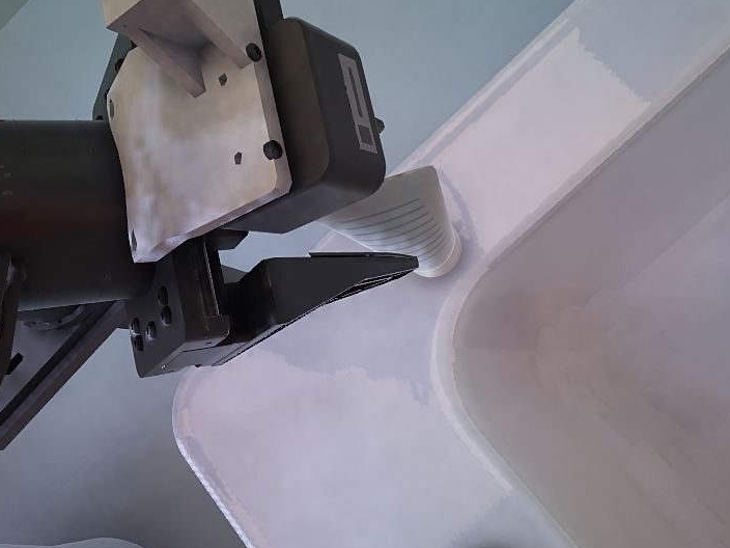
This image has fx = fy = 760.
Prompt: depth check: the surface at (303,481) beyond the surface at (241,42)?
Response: Yep.

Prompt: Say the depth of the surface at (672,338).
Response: 0.458 m.

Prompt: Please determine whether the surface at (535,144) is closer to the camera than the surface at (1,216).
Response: Nope.

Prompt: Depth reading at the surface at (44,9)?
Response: 1.394 m.

